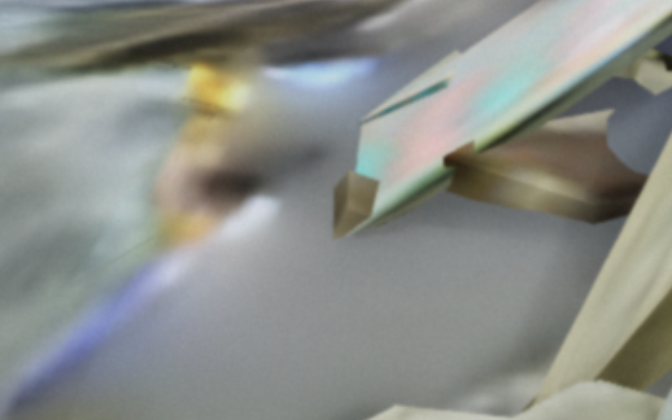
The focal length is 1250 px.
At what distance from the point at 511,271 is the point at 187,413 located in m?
0.031

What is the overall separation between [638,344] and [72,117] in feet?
0.221

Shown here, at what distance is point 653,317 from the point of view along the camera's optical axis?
0.097 meters

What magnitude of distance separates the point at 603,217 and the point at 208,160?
1.65 inches

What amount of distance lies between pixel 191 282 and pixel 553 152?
0.036 metres

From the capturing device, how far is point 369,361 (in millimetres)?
107

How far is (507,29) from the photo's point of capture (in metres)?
0.129

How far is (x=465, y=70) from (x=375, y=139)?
11 millimetres

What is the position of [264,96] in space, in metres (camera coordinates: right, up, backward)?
(-0.008, 0.012, -0.138)

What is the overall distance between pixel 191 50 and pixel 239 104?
1.3cm

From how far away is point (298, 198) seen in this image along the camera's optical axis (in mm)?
124

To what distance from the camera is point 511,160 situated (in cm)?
11.5

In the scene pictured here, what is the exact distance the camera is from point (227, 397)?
10.7 cm

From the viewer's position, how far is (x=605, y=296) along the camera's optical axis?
94 millimetres

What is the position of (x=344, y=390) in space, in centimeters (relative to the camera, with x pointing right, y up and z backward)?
(0.1, -1.5, -10.6)

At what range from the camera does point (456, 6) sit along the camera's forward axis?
143mm

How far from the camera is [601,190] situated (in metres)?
0.110

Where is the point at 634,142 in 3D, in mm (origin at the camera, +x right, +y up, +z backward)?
(27, 6, -113)
